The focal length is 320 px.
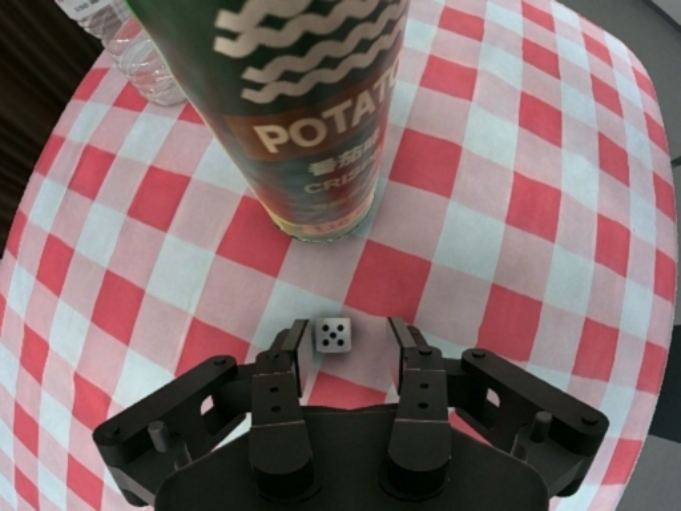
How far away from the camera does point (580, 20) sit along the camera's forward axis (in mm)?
236

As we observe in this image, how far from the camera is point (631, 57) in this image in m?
0.23

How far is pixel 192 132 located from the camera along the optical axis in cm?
20.1

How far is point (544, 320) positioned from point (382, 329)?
0.11 meters

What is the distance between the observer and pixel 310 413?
0.08 metres

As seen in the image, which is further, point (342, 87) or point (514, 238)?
point (514, 238)

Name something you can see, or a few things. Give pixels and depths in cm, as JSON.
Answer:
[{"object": "white die", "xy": [339, 338], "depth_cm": 15.8}]

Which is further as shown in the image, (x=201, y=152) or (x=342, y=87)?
(x=201, y=152)

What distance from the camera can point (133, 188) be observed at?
195 millimetres

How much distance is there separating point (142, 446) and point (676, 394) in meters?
0.48

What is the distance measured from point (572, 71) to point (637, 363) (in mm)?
266

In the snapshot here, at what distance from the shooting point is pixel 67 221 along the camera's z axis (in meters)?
0.19

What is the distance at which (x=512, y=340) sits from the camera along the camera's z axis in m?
0.17

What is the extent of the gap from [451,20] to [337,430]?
1.022ft

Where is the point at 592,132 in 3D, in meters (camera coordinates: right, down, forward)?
(0.214, -0.105, 0.200)

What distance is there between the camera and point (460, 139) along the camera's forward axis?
0.20 m

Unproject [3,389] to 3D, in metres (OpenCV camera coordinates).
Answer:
(-0.316, 0.125, 0.161)
